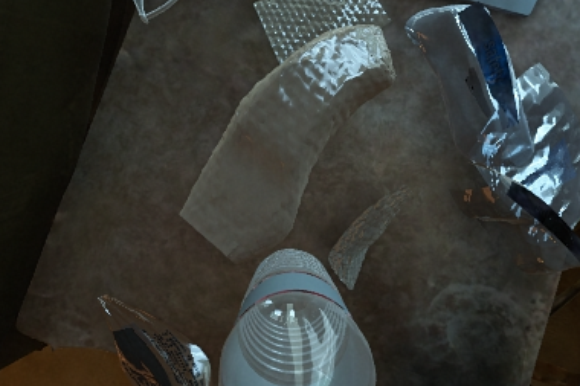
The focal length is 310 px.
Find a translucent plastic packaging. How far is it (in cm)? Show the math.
Position in the image: (231, 185)
Edges: (212, 243), (363, 24)
Size in the image = √((363 − 212)² + (243 − 24)²) = 266 px
Actual size ≈ 25.8 cm
Depth = focal length × actual size ÷ size in the image = 310 × 25.8 ÷ 266 = 30.1 cm
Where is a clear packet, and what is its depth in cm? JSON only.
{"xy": [541, 254], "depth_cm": 28.9}
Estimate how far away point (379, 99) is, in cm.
33.7
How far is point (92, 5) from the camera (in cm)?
27.9
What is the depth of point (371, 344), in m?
0.320
